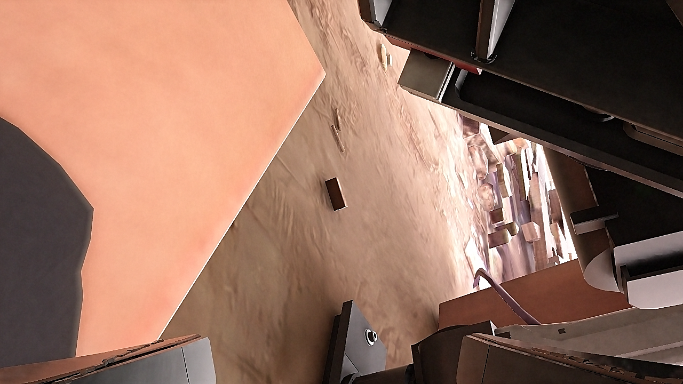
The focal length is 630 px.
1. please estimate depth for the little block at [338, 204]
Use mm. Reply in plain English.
I'd say 686 mm.
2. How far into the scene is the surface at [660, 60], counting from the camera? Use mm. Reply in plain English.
About 107 mm.
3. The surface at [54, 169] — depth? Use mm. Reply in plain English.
153 mm from the camera.
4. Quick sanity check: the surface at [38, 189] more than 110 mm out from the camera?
yes
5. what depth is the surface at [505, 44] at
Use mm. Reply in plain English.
About 115 mm from the camera.
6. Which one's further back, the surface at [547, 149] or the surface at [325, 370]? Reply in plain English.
My answer is the surface at [325, 370].
